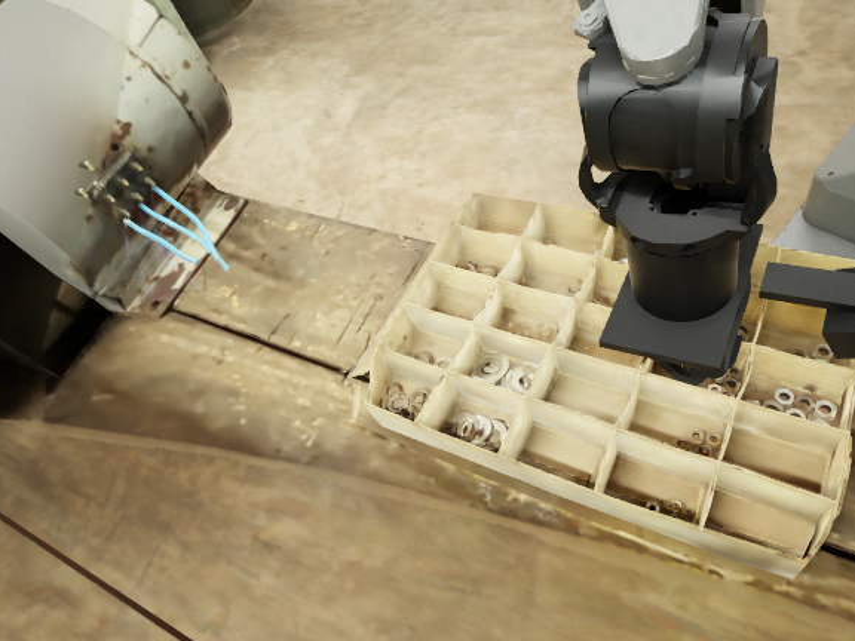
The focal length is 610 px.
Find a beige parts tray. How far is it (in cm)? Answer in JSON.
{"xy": [597, 413], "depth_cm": 43.6}
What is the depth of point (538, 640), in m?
0.366
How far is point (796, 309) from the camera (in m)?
0.419
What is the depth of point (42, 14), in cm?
51.6
